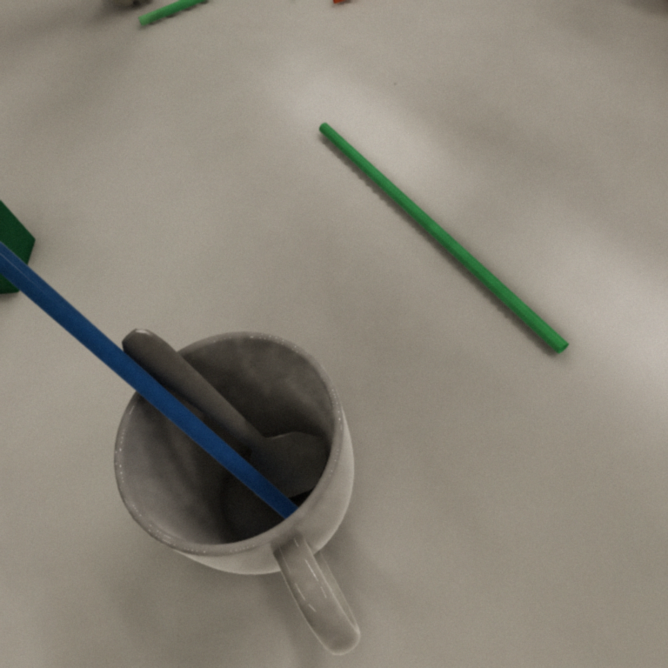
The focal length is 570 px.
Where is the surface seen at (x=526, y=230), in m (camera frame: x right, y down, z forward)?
(0.126, -0.068, 0.369)

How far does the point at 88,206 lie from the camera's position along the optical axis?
0.433 meters

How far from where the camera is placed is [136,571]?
0.953 ft

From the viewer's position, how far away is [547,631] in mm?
254

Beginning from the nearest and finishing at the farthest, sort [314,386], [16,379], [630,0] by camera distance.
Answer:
1. [314,386]
2. [16,379]
3. [630,0]

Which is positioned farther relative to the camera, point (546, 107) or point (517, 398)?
point (546, 107)

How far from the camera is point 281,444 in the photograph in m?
0.269

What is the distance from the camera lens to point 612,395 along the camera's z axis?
0.305m

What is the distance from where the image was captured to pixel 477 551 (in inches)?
10.81

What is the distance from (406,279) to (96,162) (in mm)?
278

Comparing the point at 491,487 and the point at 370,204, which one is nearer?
the point at 491,487

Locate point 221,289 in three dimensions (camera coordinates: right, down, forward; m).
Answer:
(-0.075, -0.030, 0.376)

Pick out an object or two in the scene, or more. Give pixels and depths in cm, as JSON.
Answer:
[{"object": "blue straw", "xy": [200, 434], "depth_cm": 23.8}, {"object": "spoon", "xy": [290, 467], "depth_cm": 27.9}, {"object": "green straw", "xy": [346, 147], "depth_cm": 41.8}]

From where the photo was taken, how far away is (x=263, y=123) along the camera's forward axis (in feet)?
1.499

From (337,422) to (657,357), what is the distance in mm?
205

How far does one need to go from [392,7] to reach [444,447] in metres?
0.417

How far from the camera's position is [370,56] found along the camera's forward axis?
48.3 cm

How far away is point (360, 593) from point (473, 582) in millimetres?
54
